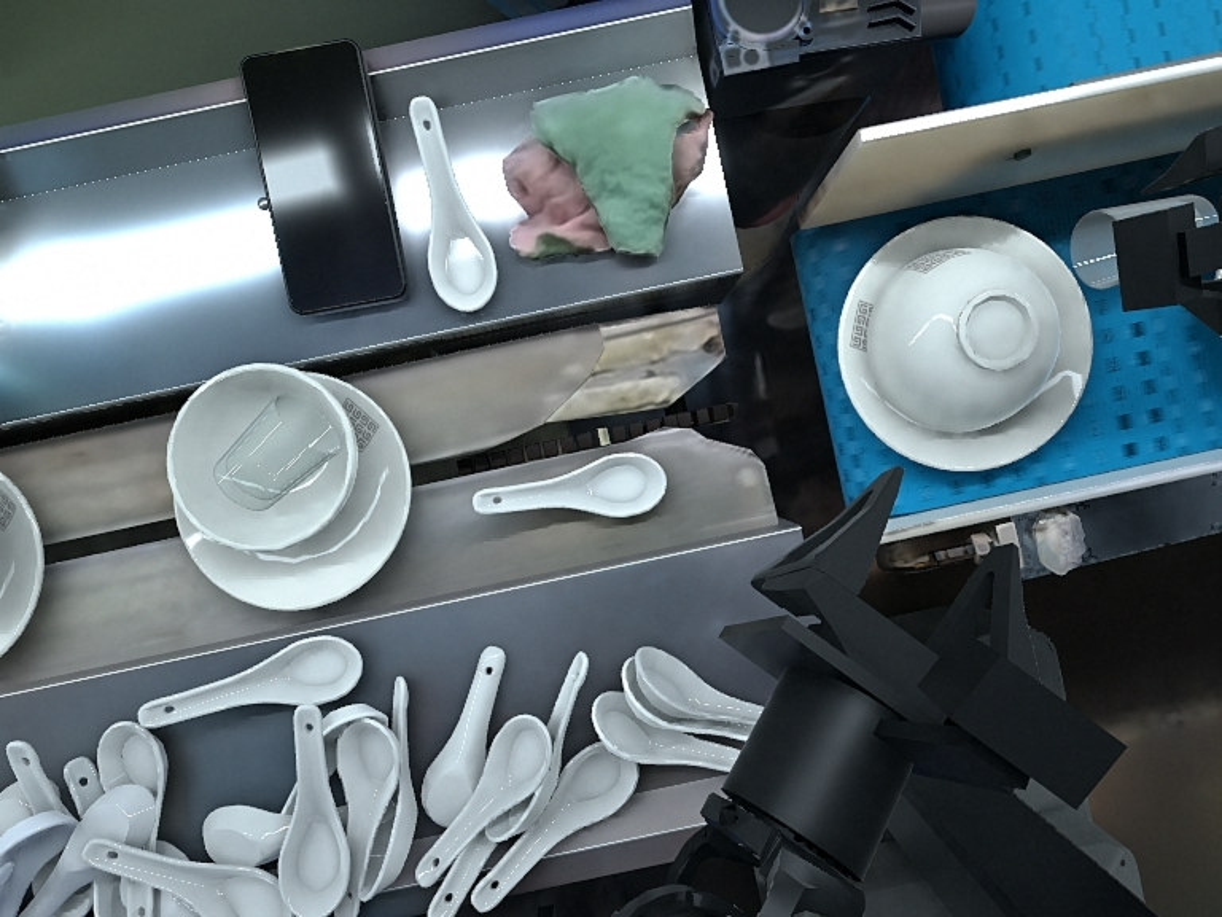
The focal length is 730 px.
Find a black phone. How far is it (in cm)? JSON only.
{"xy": [322, 89], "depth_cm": 45.5}
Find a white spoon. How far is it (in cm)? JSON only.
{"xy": [678, 688], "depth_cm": 46.8}
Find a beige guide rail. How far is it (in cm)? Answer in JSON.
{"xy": [1144, 124], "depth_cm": 40.6}
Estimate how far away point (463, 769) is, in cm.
45.1
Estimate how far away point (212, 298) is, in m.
0.479
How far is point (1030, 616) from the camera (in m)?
1.330
